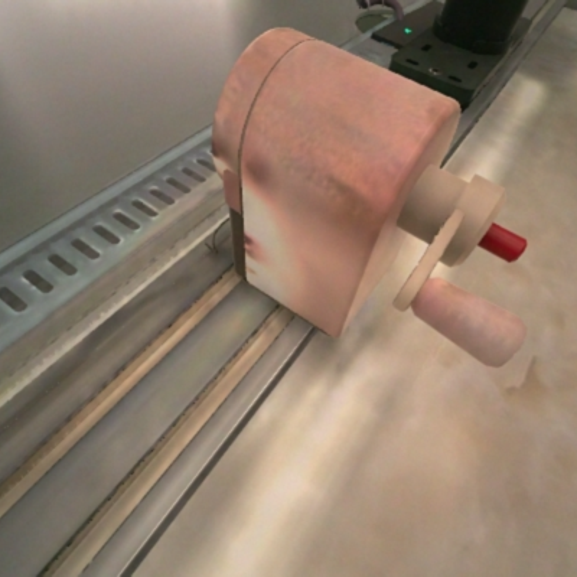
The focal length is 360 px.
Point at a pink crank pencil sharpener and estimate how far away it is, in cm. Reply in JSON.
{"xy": [333, 139], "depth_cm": 9.5}
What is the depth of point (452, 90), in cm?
27.0
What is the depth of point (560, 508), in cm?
12.5
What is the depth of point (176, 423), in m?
0.130
